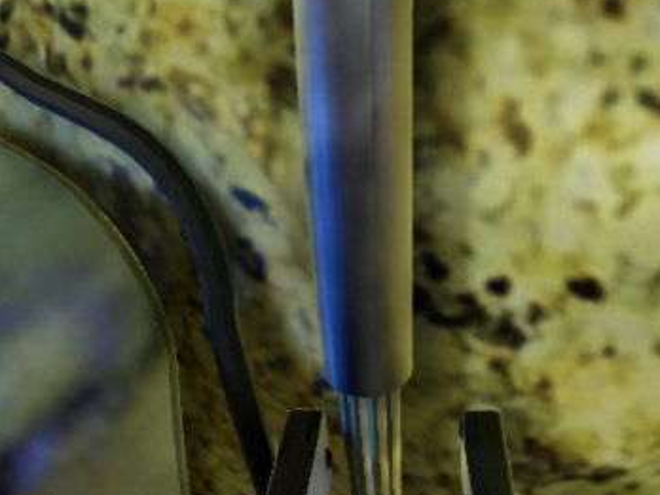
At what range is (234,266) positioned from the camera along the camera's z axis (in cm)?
13.9

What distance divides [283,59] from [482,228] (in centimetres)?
4.7

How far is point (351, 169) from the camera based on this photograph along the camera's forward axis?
87mm

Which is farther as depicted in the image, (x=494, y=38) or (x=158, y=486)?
(x=158, y=486)

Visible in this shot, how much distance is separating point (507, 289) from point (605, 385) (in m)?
0.03

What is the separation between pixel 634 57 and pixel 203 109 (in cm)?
8.1

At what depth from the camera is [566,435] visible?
0.395 ft

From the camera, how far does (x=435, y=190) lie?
0.344ft

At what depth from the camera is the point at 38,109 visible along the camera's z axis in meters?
0.15

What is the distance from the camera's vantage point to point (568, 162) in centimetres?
9.1

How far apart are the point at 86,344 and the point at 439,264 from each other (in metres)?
0.07

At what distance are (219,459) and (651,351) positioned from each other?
0.14m

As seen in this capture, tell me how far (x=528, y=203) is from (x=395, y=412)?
4.9 centimetres

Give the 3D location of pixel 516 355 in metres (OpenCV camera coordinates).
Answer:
(0.036, 0.022, 0.115)

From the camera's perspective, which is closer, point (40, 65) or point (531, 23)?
point (531, 23)

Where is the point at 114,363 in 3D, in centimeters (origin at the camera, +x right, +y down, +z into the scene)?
(-4.4, 2.3, 11.7)

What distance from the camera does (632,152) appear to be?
8.5cm

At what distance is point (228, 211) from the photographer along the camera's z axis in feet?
0.43

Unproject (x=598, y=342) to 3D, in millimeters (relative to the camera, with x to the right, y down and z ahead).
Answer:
(50, 18, 105)

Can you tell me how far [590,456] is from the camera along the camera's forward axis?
120 mm
